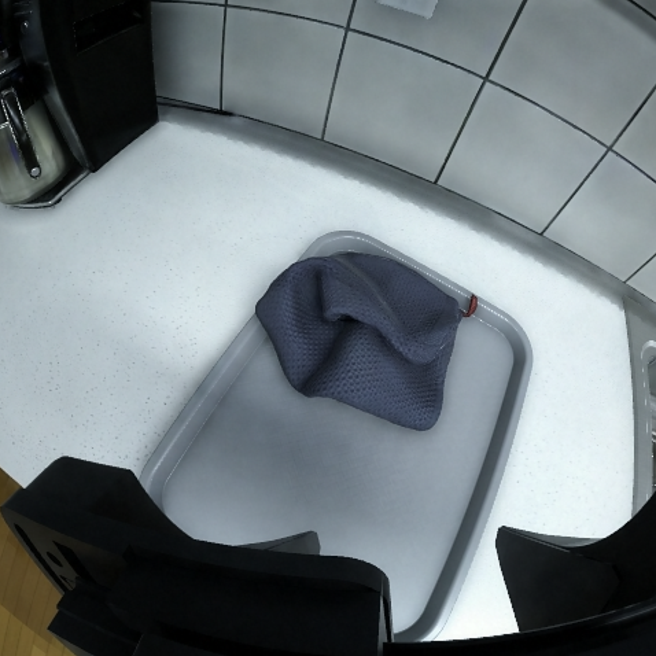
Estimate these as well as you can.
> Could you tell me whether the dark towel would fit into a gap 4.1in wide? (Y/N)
N
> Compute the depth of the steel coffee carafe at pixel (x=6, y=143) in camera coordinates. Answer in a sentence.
The steel coffee carafe at pixel (x=6, y=143) has a depth from the camera of 10.8in.
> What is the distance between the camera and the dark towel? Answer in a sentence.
From where the picture was taken, the dark towel is about 14.5in away.
